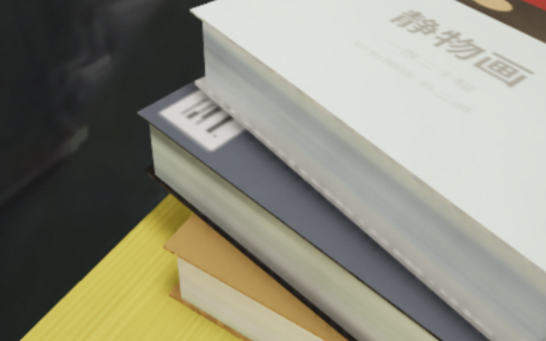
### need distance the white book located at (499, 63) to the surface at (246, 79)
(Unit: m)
0.090 m

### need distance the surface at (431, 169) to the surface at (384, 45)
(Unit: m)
0.062 m

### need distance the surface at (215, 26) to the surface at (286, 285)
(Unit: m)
0.102 m

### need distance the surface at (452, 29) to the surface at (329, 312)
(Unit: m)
0.117 m

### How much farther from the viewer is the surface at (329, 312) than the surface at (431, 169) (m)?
0.045 m

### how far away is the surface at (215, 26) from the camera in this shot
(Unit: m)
0.201 m

